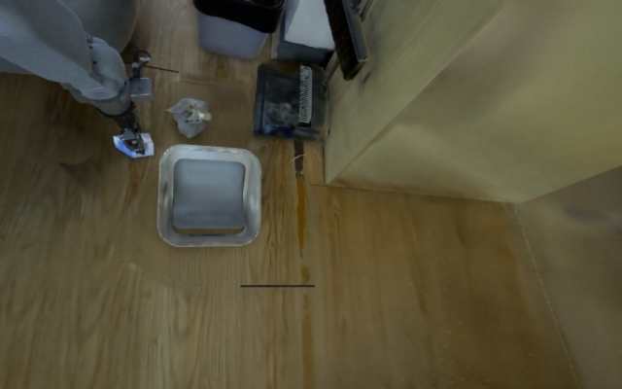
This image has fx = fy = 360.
> Tell me how far into the scene the trash bin located at (224, 34) sits, measured from the camera.
Options: 41.3 inches | 16.0 inches | 25.7 inches
41.3 inches
> Tell me how far into the scene the broom located at (357, 55) sits, measured from the camera.
Options: 19.7 inches | 12.3 inches | 7.7 inches | 31.6 inches
31.6 inches
> Tell me how far into the scene the crumpled scrap located at (194, 123) sits, measured from the camera.
Options: 74.3 inches | 291.4 inches | 147.1 inches | 37.5 inches
37.5 inches
> Tell me how far into the scene the dustpan located at (284, 108) sits, measured from the camera.
Options: 180.5 inches | 44.9 inches | 90.1 inches | 361.8 inches
44.9 inches
